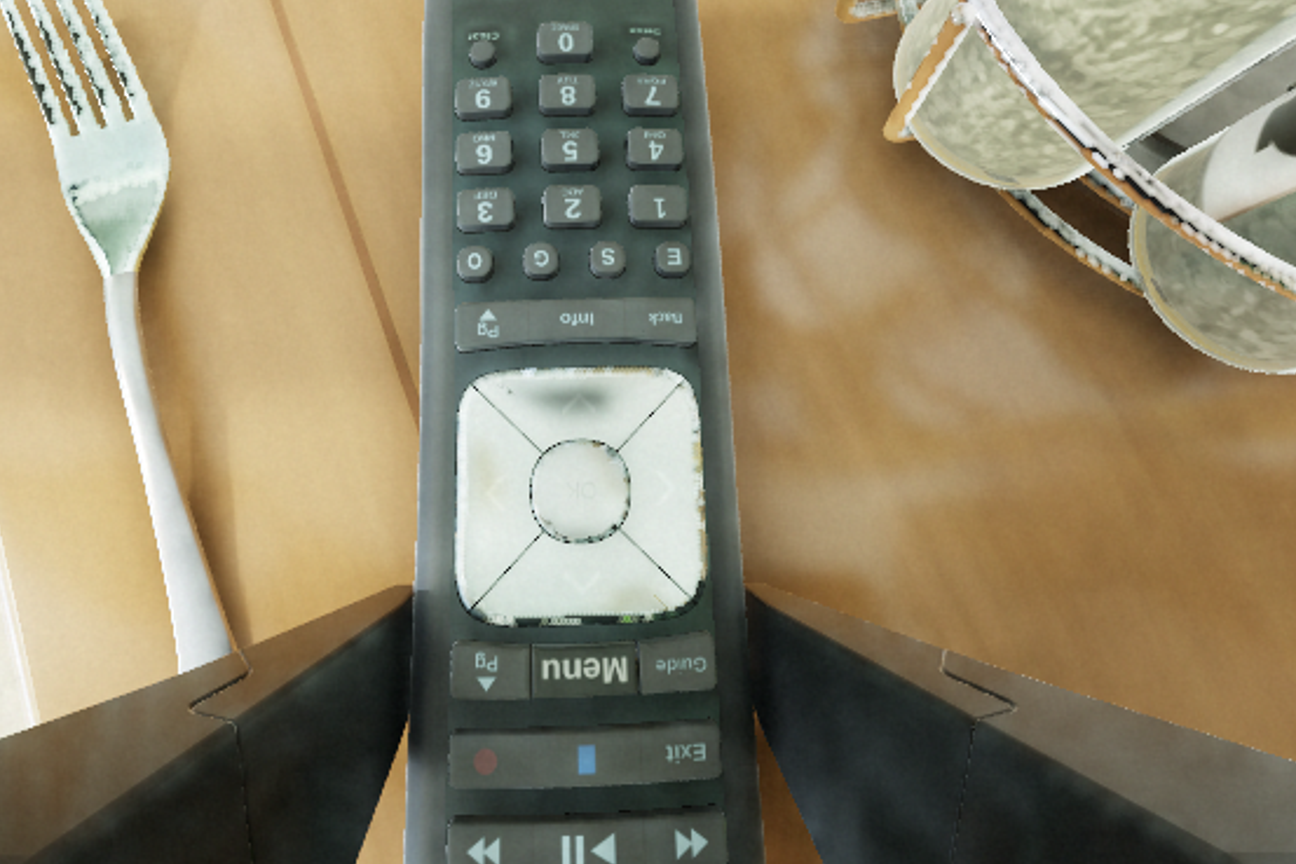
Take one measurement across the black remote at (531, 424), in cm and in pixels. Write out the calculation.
Real size: about 4.5 cm
Edges: (420, 424), (733, 424)
Size in pixels = 733 - 420 = 313 px
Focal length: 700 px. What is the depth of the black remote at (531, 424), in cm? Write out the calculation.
Depth = focal length * real size / size in pixels = 700 * 4.5 / 313 = 10.1 cm
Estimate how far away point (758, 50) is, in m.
0.15
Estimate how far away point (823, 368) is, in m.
0.14
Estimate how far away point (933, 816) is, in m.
0.06
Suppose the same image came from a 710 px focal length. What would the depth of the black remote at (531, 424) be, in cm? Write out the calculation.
Depth = focal length * real size / size in pixels = 710 * 4.5 / 313 = 10.2 cm
